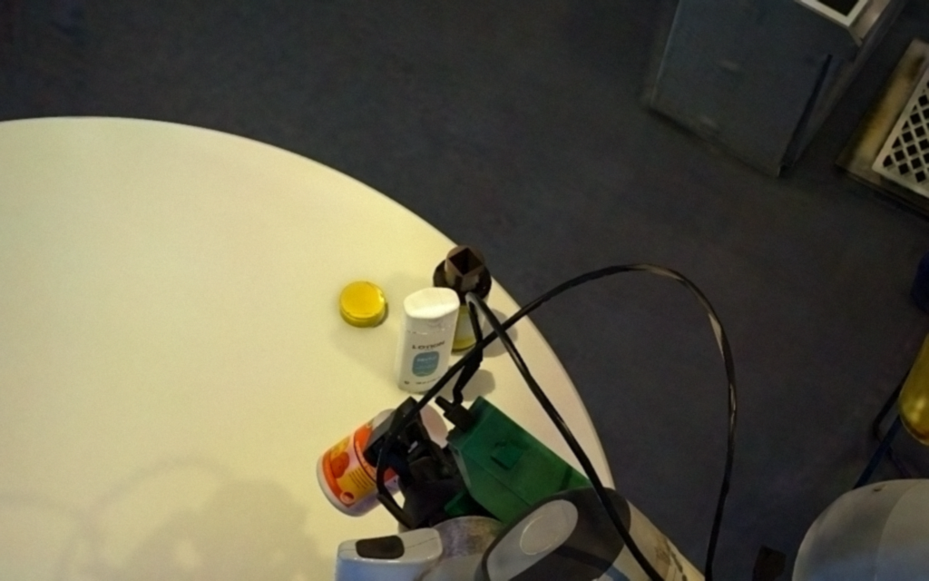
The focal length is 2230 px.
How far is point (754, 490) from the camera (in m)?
3.140
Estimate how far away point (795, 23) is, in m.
3.209
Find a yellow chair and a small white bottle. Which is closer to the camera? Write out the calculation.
Yellow chair: at (917, 415), depth ~ 235.8 cm
Small white bottle: at (418, 357), depth ~ 187.0 cm
Depths: 187.0 < 235.8
Closer to the camera: small white bottle
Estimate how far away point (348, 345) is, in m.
1.939
